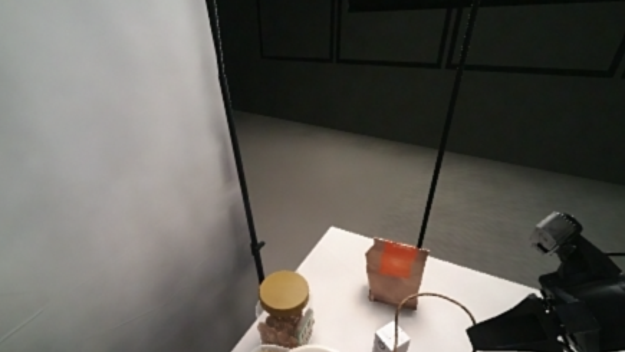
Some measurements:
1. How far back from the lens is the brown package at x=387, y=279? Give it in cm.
~65.1cm
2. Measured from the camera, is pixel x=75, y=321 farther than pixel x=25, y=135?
Yes
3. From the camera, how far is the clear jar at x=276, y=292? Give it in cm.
~51.3cm
